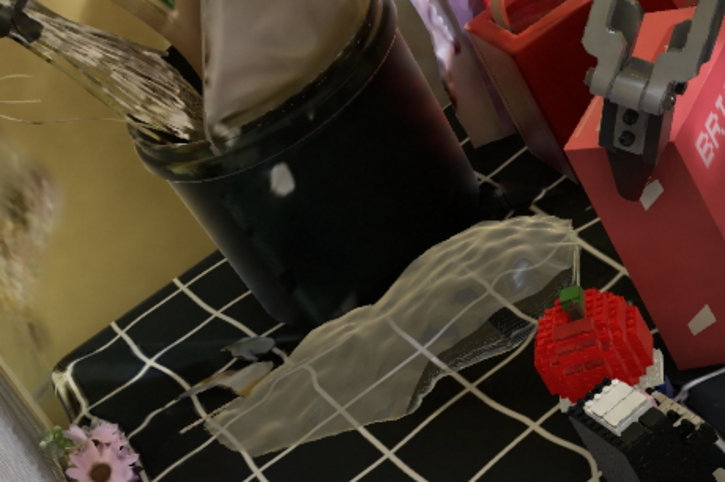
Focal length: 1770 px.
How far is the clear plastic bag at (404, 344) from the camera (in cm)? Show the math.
Actual size ≈ 16.8 cm
Endpoints: (247, 454), (571, 228)
Size in the image = √((571 − 247)² + (454 − 228)²) = 395 px
Distance from the camera = focal length × actual size ÷ size in the image = 1770 × 16.8 ÷ 395 = 75.3 cm
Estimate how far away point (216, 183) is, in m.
0.766
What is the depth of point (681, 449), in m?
0.587
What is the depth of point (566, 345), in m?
0.622
